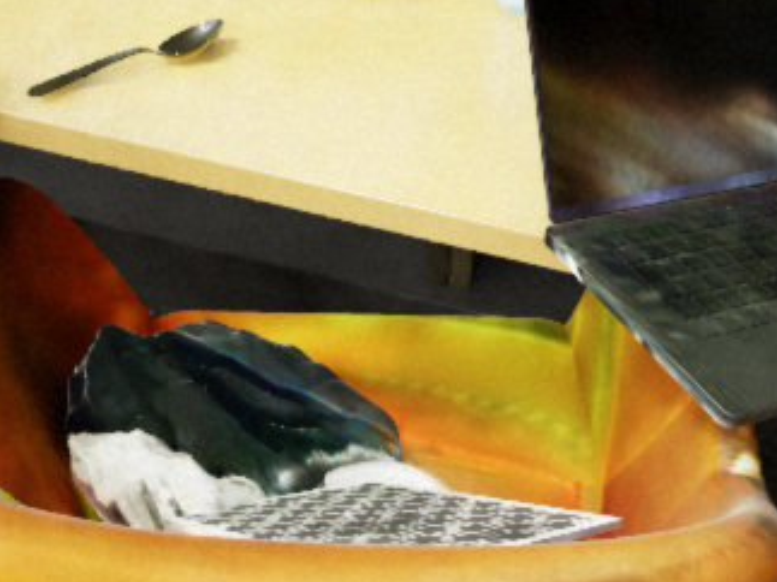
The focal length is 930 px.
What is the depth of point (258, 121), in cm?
68.7
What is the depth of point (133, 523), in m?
0.69
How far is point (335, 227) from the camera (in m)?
1.45
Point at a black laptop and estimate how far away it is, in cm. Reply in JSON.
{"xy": [770, 289], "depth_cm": 59.3}
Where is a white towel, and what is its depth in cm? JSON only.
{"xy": [133, 494], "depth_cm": 70.4}
